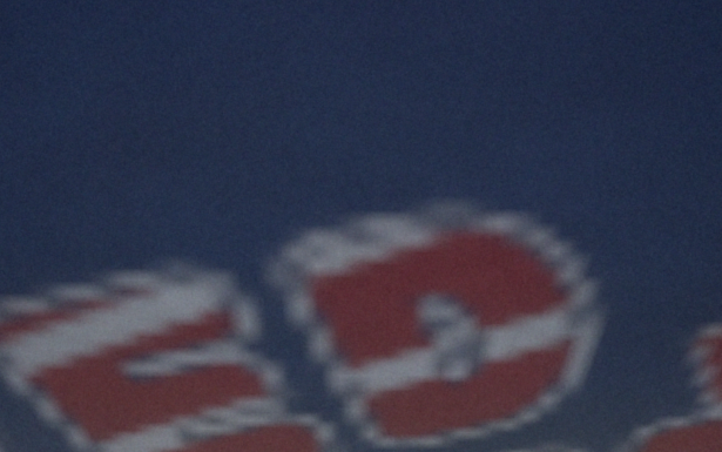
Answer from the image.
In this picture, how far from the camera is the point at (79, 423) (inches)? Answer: 3.8 in from the camera.
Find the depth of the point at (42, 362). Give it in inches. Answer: I'd say 3.5 in.
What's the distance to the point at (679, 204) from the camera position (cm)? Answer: It's about 7.4 cm away.
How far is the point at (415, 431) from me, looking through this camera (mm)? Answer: Close to 101 mm.
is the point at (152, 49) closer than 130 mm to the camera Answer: yes
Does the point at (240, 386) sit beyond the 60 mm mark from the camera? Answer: yes
